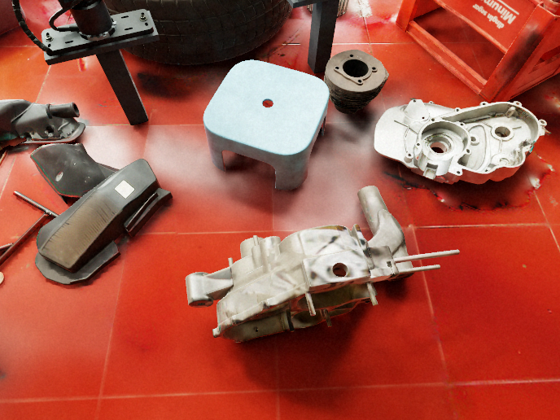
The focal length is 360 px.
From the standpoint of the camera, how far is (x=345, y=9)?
1.095 m

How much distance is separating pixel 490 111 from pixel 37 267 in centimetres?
104.4

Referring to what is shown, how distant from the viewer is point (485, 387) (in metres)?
0.635

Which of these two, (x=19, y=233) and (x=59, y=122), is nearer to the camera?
(x=19, y=233)

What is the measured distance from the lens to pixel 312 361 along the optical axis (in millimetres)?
651

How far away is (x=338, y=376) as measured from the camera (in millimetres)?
640

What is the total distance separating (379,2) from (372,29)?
0.463 ft

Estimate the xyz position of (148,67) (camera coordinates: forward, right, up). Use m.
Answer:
(0.994, -0.363, 0.395)

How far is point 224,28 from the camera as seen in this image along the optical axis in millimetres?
888

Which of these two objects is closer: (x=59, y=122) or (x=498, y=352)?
(x=498, y=352)

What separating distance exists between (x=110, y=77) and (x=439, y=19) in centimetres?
97.6

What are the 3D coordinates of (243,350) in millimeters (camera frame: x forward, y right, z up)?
(658, -65, -252)

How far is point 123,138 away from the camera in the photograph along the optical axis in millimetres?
877

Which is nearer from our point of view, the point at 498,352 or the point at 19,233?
the point at 498,352

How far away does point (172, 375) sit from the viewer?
63.8 cm

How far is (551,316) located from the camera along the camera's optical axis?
0.693m

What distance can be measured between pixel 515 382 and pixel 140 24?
956 mm
